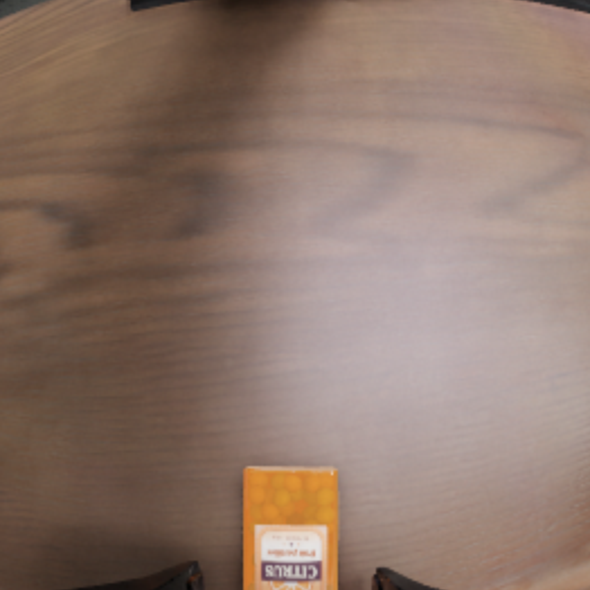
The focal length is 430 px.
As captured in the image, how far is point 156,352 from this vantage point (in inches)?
7.42

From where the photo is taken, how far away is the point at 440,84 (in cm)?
23.3

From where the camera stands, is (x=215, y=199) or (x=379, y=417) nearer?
(x=379, y=417)

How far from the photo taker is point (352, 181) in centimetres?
21.2

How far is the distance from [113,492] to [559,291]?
0.775ft

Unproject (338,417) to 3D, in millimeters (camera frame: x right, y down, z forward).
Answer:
(19, 52, 178)

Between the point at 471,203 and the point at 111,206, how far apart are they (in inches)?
7.50

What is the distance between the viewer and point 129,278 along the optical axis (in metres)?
0.200

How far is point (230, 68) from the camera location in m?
0.241

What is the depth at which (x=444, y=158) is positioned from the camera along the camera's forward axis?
0.708 feet

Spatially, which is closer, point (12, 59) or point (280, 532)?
point (280, 532)

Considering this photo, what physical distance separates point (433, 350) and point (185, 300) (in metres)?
0.115

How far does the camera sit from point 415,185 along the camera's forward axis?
21.1cm

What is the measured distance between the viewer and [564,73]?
9.44 inches

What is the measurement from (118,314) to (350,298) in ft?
0.361

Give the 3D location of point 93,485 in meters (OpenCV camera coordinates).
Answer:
(-0.093, 0.088, 0.170)

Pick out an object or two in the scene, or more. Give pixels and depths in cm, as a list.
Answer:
- orange candy box (282, 503): 15.4 cm

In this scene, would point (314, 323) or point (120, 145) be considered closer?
point (314, 323)
